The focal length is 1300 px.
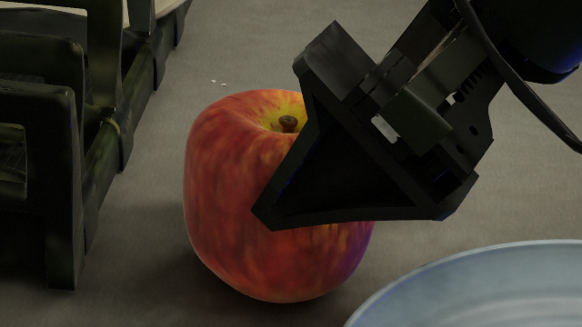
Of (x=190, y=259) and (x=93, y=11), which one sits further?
(x=93, y=11)

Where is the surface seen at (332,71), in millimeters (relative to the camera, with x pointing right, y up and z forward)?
(11, 25, 351)

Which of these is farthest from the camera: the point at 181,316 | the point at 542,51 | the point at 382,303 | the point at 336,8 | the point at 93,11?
the point at 336,8

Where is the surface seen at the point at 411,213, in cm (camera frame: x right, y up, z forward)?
(3.4, -1.4, 36.5)

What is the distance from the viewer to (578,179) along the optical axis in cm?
55.6

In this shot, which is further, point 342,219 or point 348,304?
point 348,304

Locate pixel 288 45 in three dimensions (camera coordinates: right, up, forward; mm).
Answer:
(-1, 60, 660)

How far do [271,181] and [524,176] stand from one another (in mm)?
186

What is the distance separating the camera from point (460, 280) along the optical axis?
45.0cm

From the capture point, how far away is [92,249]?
19.29 inches

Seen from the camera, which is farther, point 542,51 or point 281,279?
point 281,279

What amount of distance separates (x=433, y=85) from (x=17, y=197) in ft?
0.574

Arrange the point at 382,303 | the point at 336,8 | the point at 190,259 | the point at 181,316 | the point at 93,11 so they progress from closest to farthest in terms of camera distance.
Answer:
the point at 382,303
the point at 181,316
the point at 190,259
the point at 93,11
the point at 336,8

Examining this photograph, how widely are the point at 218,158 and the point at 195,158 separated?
0.041 feet

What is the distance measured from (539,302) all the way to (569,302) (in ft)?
0.036

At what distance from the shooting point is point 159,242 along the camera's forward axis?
1.628 ft

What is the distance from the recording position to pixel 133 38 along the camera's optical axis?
23.33 inches

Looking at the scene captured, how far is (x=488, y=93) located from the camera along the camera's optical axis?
0.369 metres

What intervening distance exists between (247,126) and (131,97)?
0.414 feet

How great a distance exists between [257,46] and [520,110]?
0.137m

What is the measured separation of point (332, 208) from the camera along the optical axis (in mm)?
394

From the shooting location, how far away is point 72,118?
0.433m

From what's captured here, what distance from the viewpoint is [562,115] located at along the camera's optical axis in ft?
1.995
